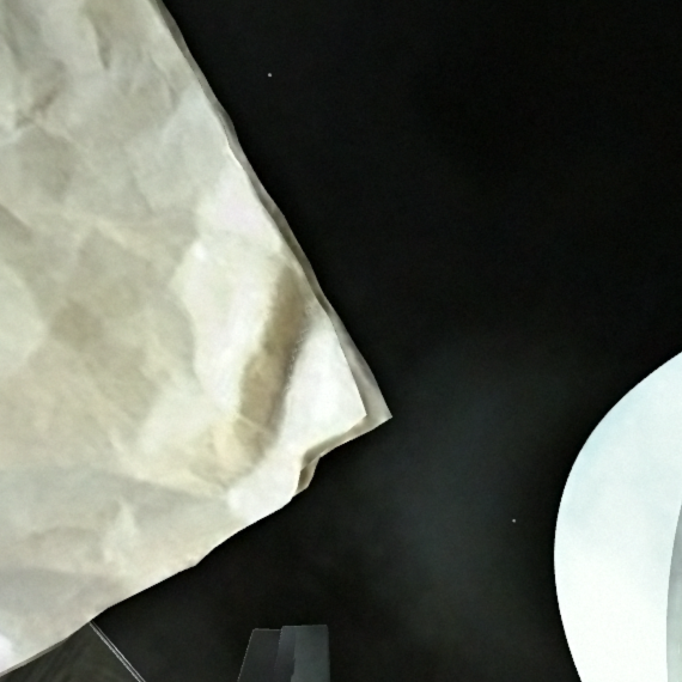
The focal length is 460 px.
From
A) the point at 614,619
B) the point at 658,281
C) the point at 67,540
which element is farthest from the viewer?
the point at 658,281

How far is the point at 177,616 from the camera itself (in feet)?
0.341

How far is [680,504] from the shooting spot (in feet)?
0.226

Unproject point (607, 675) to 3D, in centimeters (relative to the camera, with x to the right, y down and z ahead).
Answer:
(4.6, 5.7, 7.8)

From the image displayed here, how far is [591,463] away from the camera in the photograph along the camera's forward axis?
0.323 ft

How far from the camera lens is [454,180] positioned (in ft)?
0.457

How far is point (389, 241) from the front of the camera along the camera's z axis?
131 mm

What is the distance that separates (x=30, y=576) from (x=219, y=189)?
0.323 feet

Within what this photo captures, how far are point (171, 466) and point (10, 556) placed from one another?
0.037m

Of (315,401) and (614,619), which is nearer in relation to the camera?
(614,619)

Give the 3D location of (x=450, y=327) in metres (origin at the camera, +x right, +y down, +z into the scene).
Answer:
(0.031, -0.004, 0.132)

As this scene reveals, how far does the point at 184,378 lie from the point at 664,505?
9.6 cm

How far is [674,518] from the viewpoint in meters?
0.069

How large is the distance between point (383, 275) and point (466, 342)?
30 mm

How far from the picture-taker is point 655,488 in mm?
75

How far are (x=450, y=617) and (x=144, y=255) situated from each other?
0.401ft

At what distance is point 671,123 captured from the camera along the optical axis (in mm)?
163

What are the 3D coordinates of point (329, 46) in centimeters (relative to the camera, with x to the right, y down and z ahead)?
(-0.4, -8.5, 13.6)

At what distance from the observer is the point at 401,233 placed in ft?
0.435

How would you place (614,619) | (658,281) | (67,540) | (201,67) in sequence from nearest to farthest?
(614,619)
(67,540)
(201,67)
(658,281)

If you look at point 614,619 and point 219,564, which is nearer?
point 614,619

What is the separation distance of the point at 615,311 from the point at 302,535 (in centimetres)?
11.6
